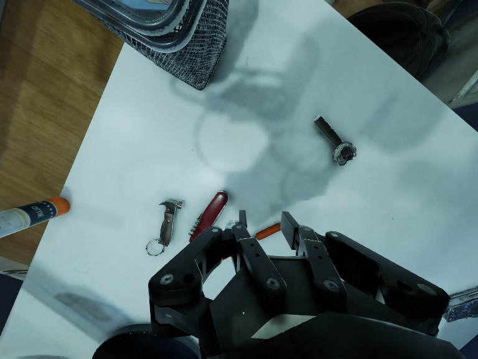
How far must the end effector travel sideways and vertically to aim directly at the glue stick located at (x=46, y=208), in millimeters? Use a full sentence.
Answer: The planar move that aligns the end effector with the glue stick located at (x=46, y=208) is 272 millimeters left and 3 millimeters up.
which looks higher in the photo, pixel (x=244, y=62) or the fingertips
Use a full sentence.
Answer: Pixel (x=244, y=62) is higher in the photo.
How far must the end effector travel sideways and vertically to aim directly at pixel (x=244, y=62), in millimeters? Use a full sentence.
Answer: The planar move that aligns the end effector with pixel (x=244, y=62) is 20 millimeters left and 183 millimeters up.
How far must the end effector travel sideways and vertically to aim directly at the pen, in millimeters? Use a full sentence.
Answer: The planar move that aligns the end effector with the pen is 17 millimeters right and 42 millimeters down.
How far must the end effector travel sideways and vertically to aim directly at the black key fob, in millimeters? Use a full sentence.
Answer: The planar move that aligns the end effector with the black key fob is 111 millimeters right and 70 millimeters up.
